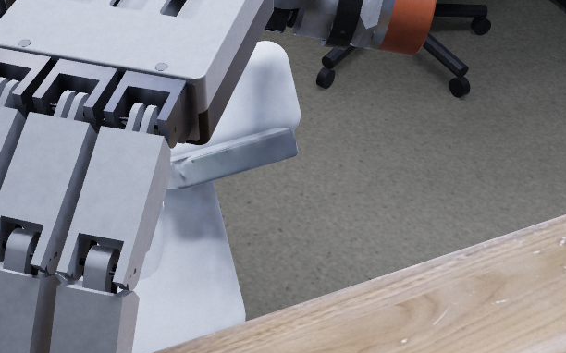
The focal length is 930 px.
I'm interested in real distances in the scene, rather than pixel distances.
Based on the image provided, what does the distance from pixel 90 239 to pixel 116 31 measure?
0.321 feet

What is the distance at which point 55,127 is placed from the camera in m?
0.37

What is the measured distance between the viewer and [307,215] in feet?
6.91

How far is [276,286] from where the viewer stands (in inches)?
75.89

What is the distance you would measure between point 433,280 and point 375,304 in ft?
0.19

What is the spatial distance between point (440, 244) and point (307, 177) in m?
0.36

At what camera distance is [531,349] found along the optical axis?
685 mm

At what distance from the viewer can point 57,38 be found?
1.305ft

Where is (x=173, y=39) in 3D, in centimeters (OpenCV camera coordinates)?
(-4.7, -5.9, 39.8)

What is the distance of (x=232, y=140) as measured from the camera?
37.09 inches

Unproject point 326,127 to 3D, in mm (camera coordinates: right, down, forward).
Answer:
(113, -127, 2381)

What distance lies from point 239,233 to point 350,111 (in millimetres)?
567

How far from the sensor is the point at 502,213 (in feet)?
7.10

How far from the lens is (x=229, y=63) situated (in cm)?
41.4

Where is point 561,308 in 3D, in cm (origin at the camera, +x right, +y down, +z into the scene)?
(21.6, 10.2, 72.1)

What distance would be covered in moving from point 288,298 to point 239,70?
4.920 ft

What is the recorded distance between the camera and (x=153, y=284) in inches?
36.59
